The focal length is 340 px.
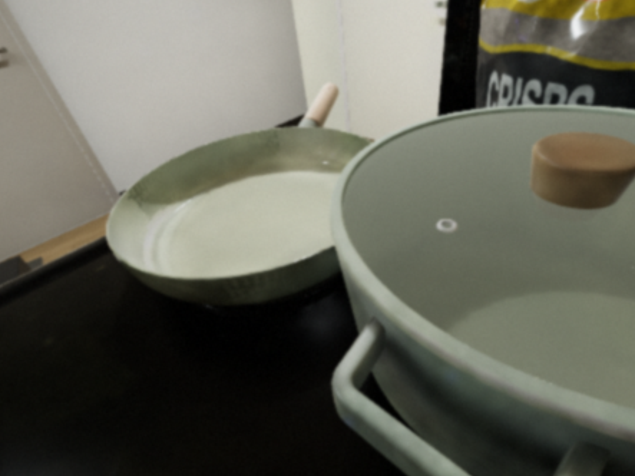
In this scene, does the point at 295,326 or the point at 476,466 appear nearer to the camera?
the point at 476,466

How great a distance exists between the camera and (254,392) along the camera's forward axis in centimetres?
24.3

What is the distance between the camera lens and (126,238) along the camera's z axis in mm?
346

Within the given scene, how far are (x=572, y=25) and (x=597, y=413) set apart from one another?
332 millimetres

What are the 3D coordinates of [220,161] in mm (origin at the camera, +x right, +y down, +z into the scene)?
(-132, -104, 468)

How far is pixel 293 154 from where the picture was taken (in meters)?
0.47

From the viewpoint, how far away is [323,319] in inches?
11.24

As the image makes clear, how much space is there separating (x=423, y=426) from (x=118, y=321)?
278 millimetres

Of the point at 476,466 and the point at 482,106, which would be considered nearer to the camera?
the point at 476,466

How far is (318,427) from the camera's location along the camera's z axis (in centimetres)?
21.8

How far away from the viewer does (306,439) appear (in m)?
0.21

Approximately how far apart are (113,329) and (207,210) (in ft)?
0.54

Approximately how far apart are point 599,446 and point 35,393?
351 millimetres

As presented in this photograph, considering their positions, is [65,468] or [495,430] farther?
[65,468]

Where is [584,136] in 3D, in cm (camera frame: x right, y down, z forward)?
(13.3, -5.0, 16.8)

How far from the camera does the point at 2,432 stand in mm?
247

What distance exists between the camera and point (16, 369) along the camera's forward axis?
0.948ft
